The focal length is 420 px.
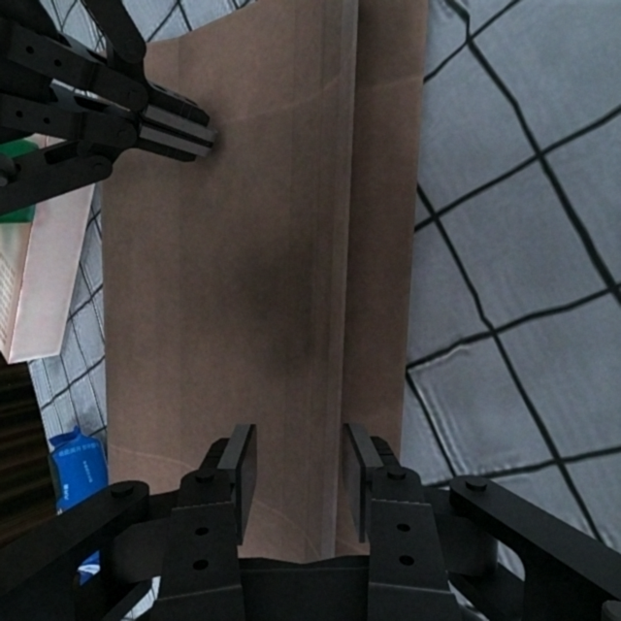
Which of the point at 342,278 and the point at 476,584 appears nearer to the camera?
the point at 476,584

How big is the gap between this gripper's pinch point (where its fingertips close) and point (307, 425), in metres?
0.049

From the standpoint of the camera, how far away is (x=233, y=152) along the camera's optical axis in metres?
0.216

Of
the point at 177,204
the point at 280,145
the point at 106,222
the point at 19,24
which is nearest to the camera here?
the point at 19,24

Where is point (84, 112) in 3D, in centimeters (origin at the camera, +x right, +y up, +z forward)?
(-9.4, 8.3, 17.6)

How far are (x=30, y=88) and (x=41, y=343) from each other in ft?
0.793

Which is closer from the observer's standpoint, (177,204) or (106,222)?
(177,204)

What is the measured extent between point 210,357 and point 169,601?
187 millimetres

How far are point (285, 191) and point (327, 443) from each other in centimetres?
11.4

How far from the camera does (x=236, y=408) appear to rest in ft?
0.756

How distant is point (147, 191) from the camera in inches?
9.94

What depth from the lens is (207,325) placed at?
9.44 inches

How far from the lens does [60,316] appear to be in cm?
34.5

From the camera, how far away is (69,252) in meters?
0.320

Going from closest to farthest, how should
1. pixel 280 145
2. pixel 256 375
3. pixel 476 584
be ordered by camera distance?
1. pixel 476 584
2. pixel 280 145
3. pixel 256 375

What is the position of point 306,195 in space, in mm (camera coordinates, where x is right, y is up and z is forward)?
(-2, 51, 187)

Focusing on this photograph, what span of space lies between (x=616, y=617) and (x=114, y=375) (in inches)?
10.86

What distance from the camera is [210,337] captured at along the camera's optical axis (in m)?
0.239

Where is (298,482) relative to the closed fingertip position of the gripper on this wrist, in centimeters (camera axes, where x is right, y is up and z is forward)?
(-0.2, -3.2, 5.7)

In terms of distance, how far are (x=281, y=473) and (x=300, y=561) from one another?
41 millimetres

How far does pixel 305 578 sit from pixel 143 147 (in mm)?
197

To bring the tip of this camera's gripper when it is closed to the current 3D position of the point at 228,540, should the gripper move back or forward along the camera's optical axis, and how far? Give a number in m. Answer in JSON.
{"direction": "back", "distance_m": 0.072}

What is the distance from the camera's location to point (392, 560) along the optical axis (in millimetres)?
69

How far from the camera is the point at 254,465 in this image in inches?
5.71

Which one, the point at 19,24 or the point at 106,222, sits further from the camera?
the point at 106,222

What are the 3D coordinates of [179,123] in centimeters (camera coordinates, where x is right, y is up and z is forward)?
(-6.2, 8.9, 20.1)

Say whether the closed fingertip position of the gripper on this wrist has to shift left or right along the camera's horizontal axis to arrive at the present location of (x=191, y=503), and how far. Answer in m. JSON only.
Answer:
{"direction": "left", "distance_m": 0.023}
